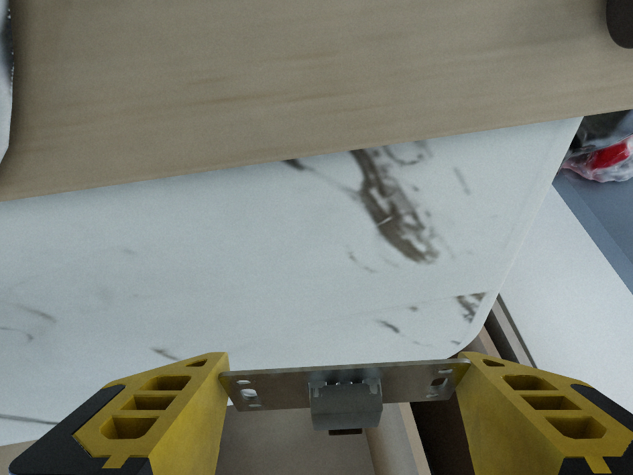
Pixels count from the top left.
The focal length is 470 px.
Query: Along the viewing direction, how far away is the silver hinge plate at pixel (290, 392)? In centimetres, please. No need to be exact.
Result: about 15 cm
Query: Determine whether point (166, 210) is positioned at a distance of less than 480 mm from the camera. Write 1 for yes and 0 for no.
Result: 1
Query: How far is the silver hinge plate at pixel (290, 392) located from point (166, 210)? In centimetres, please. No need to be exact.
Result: about 10 cm
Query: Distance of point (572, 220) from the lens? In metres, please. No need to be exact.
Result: about 0.97 m
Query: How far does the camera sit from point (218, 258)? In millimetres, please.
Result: about 227 mm
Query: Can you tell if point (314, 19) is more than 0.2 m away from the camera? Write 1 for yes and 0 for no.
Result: 0
